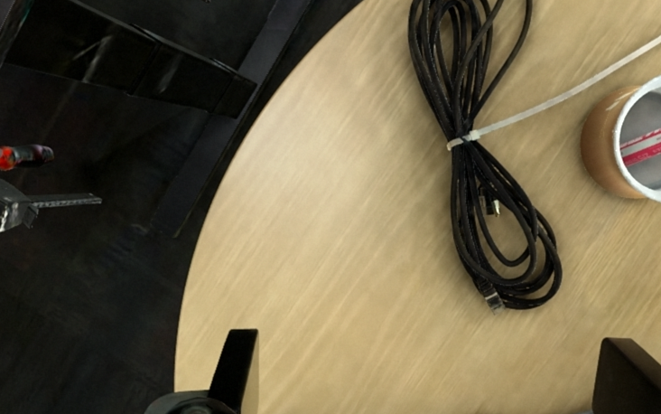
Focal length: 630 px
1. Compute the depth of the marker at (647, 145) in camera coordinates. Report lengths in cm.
Depth: 47.2 cm.
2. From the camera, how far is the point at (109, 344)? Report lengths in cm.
140.2 cm, roughly.
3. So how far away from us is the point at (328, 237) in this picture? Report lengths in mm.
561 mm or so.
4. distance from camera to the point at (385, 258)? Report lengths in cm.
It's 55.6 cm away.
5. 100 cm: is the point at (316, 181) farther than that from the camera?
nope
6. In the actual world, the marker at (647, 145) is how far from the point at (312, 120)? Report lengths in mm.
approx 270 mm
